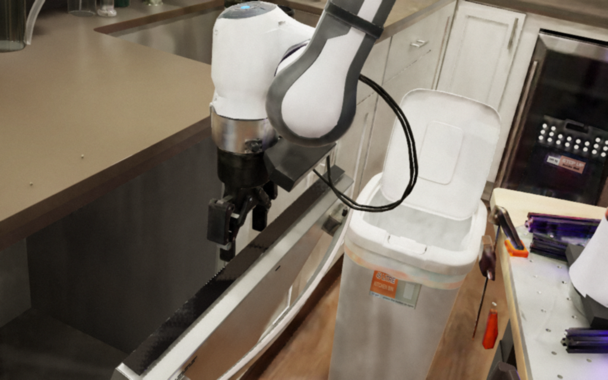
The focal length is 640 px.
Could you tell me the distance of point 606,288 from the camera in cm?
79.2

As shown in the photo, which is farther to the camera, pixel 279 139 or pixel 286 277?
pixel 286 277

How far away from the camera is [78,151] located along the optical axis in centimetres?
89.5

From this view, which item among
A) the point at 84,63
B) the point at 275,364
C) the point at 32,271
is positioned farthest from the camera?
the point at 275,364

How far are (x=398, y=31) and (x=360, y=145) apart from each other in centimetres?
36.7

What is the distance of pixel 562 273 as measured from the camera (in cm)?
90.7

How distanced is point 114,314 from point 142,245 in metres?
0.252

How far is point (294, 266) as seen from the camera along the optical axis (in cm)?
114.6

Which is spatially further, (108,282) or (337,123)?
(108,282)

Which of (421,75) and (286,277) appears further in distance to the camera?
(421,75)

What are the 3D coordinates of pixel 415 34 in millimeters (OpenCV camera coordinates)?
(376, -525, 2174)

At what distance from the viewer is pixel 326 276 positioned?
90.18 inches

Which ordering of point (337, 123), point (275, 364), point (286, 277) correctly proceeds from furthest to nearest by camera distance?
point (275, 364) → point (286, 277) → point (337, 123)

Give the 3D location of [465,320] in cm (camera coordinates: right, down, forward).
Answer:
(54.7, 44.2, 217.4)

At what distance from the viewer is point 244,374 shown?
181.9 centimetres

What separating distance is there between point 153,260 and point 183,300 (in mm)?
114

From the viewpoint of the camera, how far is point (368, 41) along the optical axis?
2.200 feet

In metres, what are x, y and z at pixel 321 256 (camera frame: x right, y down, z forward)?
(0.055, 0.211, 2.034)

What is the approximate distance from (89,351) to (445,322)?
89.2 centimetres

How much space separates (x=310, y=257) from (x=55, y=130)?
43.25 inches

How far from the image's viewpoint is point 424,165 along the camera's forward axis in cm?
169.2

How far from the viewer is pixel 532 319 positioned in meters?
0.802
